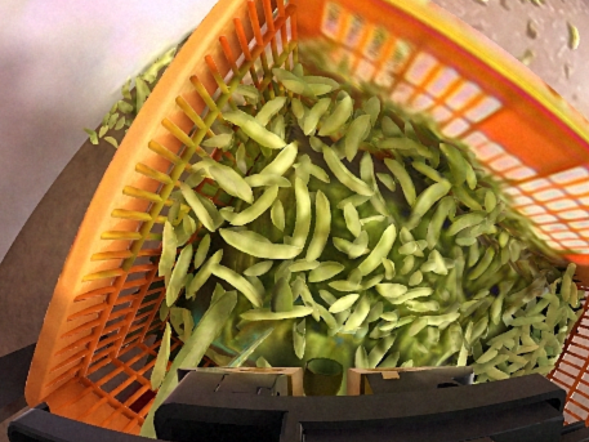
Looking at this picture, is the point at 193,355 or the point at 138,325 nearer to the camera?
the point at 193,355

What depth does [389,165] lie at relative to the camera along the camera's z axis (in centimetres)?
27.4

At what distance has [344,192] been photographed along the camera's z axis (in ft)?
0.859

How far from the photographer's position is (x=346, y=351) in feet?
0.909

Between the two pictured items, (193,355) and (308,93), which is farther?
(308,93)

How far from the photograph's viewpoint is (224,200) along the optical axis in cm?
35.1

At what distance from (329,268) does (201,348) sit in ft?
0.339

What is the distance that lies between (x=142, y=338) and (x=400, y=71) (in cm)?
32.9

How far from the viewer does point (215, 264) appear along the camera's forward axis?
0.780 feet

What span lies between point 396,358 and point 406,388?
26.0 cm

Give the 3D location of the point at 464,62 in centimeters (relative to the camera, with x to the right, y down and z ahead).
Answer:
(10.7, -10.2, 19.5)

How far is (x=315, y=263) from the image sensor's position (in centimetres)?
25.2

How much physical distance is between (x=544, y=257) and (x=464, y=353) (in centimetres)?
20.1

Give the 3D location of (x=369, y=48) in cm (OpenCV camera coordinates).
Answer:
(5.4, -12.8, 24.0)

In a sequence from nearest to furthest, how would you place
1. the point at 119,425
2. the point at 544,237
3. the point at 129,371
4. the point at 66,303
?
the point at 66,303, the point at 119,425, the point at 129,371, the point at 544,237

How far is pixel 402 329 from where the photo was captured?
31.0 centimetres

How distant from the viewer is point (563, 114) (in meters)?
0.175
